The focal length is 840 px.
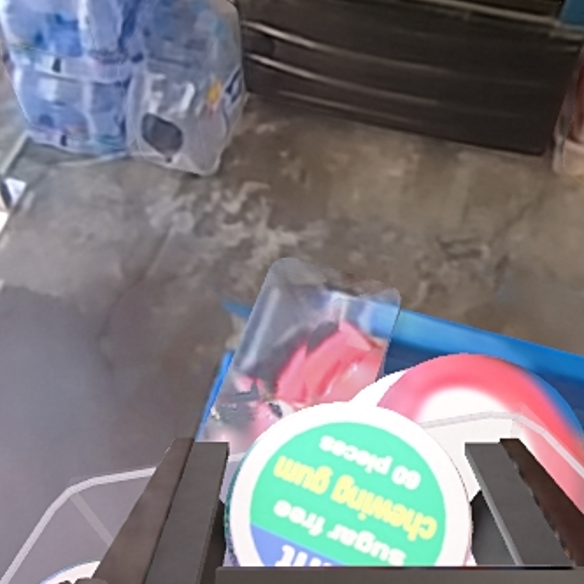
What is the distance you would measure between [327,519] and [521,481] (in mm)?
40

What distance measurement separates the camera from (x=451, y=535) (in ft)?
0.55

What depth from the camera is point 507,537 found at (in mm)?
139

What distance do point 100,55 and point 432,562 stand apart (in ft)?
4.54

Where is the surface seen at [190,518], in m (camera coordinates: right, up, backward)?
(-0.018, -0.039, -0.144)

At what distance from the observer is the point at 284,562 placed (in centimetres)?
16.6

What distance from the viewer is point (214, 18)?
146.2 centimetres

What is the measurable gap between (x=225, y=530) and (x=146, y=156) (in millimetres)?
1469

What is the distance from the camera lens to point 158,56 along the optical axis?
4.638 feet

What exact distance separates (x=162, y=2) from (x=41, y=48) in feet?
0.73

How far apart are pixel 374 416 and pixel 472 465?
2.4cm

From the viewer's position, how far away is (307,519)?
0.559ft

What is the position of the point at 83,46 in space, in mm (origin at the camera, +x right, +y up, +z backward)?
(-343, 402, -1405)

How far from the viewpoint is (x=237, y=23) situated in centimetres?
149.7

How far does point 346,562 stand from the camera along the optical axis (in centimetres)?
16.6

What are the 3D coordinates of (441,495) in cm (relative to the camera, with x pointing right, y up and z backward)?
(3.1, -4.2, -17.3)

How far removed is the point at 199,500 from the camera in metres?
0.15
